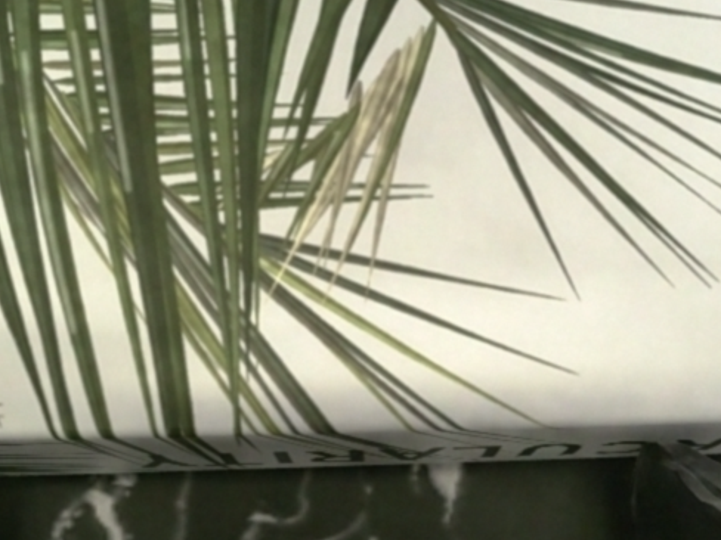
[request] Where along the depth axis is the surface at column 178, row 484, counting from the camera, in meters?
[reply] Its depth is about 0.166 meters.
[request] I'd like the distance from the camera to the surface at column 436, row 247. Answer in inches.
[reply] Looks like 5.3 inches.
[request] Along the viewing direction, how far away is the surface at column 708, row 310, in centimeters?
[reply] It's about 13.2 centimeters away.
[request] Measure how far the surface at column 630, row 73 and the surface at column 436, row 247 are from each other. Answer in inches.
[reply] It comes to 1.4 inches.
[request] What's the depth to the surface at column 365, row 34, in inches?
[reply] That's 5.6 inches.
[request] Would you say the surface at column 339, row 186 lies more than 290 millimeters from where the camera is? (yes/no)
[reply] no
